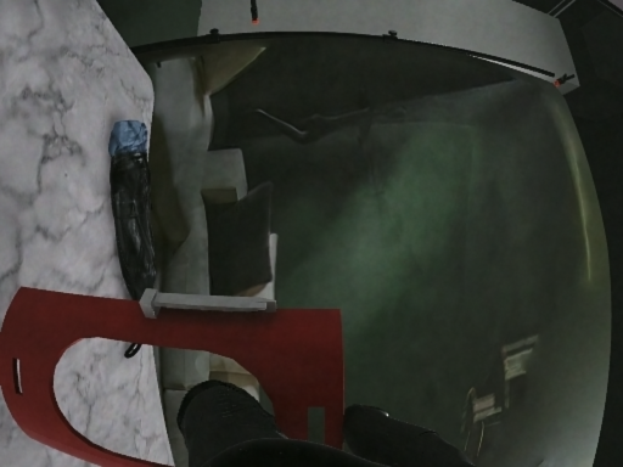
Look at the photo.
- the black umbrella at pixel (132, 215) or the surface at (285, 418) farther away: the black umbrella at pixel (132, 215)
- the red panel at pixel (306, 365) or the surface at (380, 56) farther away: the surface at (380, 56)
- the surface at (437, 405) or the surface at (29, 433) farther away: the surface at (437, 405)
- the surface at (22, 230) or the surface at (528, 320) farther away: the surface at (528, 320)
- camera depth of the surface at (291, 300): 686mm
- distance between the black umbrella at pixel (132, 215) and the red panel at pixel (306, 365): 299mm
